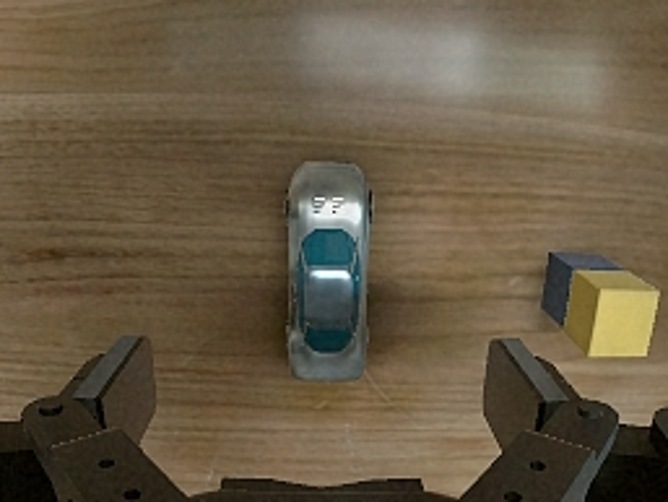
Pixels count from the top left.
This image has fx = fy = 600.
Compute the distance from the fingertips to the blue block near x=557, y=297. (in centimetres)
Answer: 12.3 centimetres.
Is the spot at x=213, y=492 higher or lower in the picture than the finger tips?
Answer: Lower.
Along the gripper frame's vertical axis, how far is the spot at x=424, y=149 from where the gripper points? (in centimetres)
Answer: Up: 4.9 centimetres.
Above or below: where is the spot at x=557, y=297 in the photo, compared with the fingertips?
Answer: Above.
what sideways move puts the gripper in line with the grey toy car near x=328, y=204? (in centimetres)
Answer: Right: 0.4 centimetres.
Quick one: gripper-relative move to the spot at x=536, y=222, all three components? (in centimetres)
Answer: Right: 9.1 centimetres, up: 2.1 centimetres, forward: 9.2 centimetres.
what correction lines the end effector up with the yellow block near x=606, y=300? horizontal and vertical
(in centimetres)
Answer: Right: 10.1 centimetres, up: 0.3 centimetres.
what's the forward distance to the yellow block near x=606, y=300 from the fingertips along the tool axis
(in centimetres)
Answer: 4.0 centimetres.
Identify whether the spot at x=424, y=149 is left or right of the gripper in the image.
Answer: Right.
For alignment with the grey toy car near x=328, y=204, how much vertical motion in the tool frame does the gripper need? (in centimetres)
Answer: Up: 2.9 centimetres.
